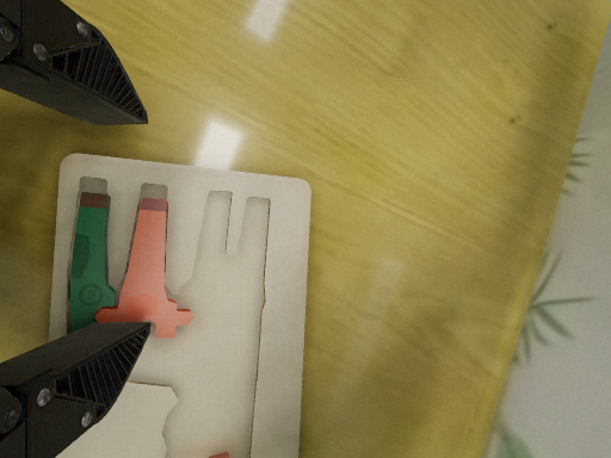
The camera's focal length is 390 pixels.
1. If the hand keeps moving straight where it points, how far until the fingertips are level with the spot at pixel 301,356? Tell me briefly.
49 millimeters along the approach axis.
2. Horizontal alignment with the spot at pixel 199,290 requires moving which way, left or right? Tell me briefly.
Right, judging by the image.
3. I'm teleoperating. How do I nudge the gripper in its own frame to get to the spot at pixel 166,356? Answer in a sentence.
Move 4 millimeters right, 66 millimeters down and 19 millimeters forward.
